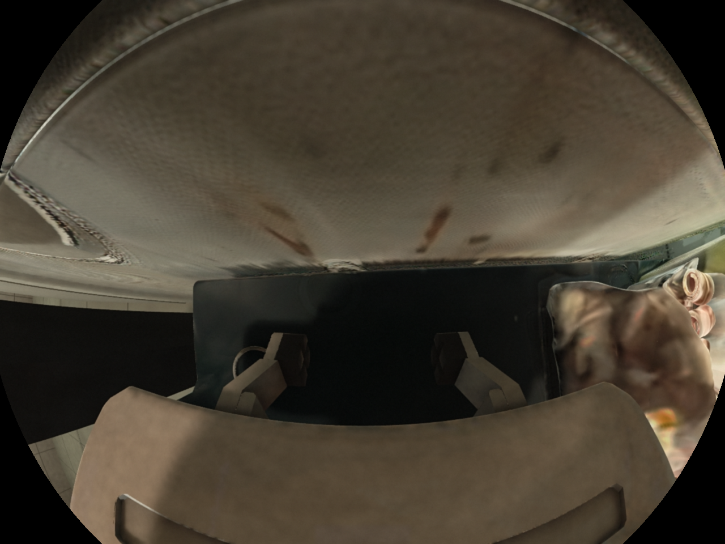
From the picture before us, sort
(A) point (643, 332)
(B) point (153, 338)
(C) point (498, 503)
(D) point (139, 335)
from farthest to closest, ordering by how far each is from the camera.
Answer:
(B) point (153, 338), (D) point (139, 335), (A) point (643, 332), (C) point (498, 503)

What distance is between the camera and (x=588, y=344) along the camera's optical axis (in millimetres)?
110

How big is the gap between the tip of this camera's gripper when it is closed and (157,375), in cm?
50.1

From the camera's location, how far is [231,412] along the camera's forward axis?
0.069 m

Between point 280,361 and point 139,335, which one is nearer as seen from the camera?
point 280,361

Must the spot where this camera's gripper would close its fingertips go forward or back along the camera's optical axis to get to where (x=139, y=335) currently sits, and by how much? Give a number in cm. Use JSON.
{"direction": "forward", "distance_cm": 22.9}

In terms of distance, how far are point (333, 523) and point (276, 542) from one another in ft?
0.047

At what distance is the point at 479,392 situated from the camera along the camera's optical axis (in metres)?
0.088

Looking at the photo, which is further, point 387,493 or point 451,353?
point 451,353

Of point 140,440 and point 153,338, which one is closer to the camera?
point 140,440

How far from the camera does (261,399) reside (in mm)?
87

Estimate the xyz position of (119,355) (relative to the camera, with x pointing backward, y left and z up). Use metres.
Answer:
(-0.257, 0.369, -0.126)

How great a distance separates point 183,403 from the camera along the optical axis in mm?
62

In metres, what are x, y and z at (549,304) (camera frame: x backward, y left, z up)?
(-0.152, -0.134, -0.023)

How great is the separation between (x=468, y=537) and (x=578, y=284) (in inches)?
6.37

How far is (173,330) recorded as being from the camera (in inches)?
17.94

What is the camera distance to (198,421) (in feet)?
0.188

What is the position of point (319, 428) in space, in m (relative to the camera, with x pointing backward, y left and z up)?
(-0.062, 0.012, -0.043)

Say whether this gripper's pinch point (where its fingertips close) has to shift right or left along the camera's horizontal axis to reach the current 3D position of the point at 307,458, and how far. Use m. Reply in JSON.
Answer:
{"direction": "left", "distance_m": 0.018}

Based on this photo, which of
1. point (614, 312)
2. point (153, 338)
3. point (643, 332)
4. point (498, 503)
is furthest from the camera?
point (153, 338)

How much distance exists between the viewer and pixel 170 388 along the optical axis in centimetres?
41.5

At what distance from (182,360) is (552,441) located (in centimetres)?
60.4

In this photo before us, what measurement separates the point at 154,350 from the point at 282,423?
0.455m

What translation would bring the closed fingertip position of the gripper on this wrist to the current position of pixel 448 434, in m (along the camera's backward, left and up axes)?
(0.056, -0.019, -0.012)

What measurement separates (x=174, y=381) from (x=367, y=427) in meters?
0.583

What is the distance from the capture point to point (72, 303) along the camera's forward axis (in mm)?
878
